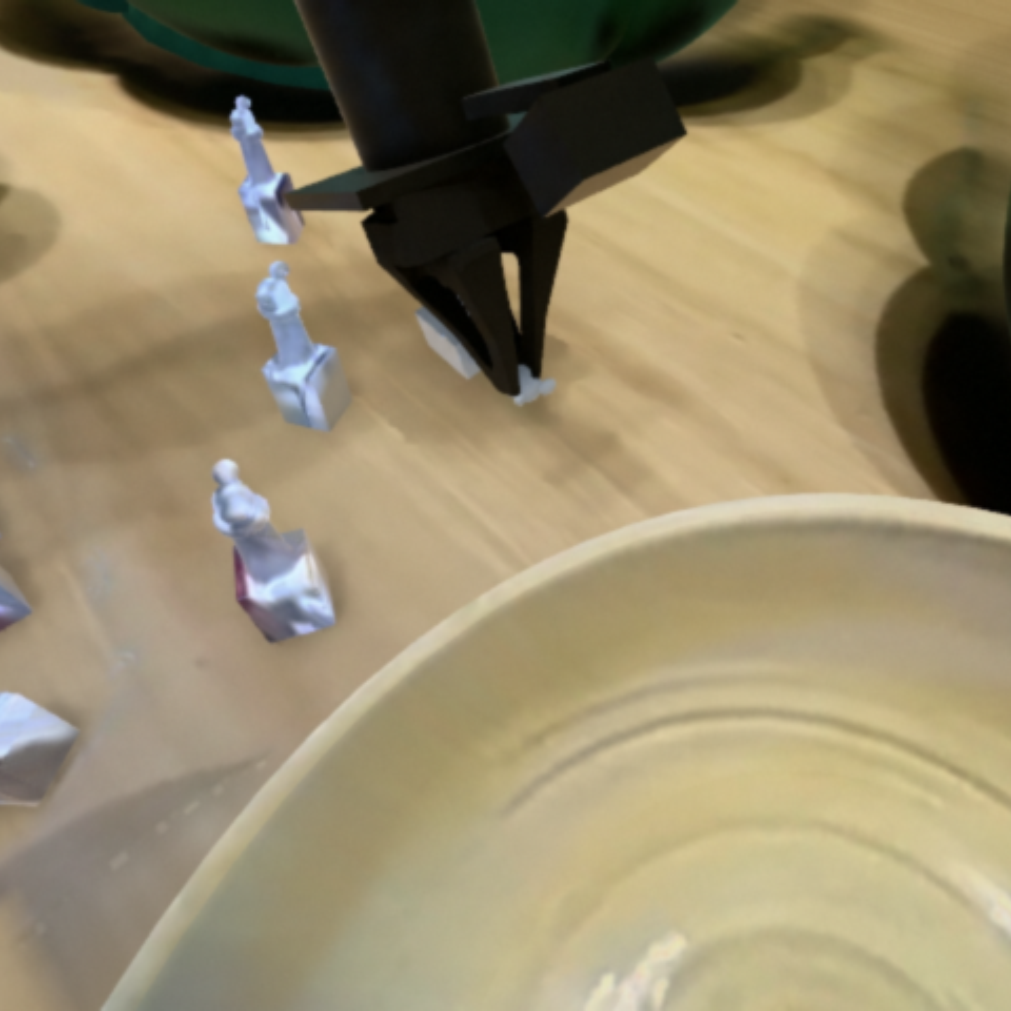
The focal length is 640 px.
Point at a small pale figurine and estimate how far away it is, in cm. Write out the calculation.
Position in the image: (321, 390)
Edges: (263, 280), (330, 429)
Size in pixels = sqrt((330 - 263)^2 + (429 - 280)^2) = 163 px
True size: about 7.1 cm
Depth = focal length * true size / size in pixels = 640 * 7.1 / 163 = 27.9 cm
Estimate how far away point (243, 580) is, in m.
0.218
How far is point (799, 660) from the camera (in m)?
0.188
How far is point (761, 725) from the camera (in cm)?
19.3
